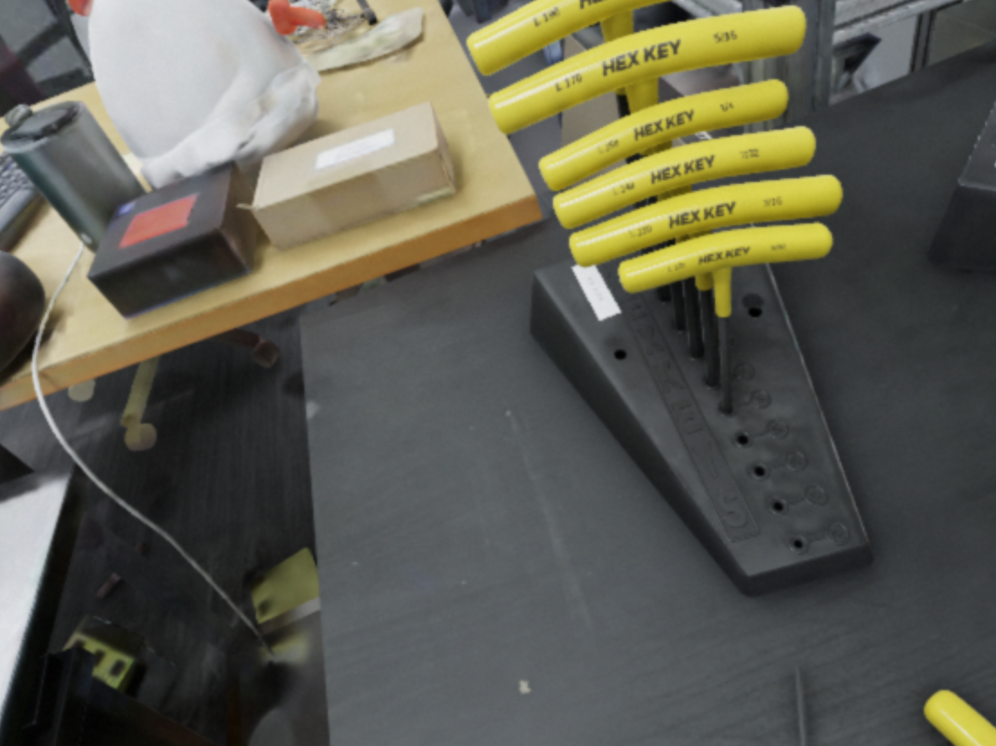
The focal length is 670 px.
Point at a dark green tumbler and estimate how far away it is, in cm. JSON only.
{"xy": [65, 161], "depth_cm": 58.4}
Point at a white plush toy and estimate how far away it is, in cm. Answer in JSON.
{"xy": [170, 51], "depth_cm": 54.5}
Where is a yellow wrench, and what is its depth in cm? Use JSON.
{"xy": [665, 217], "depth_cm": 26.4}
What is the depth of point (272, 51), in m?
0.602
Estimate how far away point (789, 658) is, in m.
0.265
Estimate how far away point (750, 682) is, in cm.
26.4
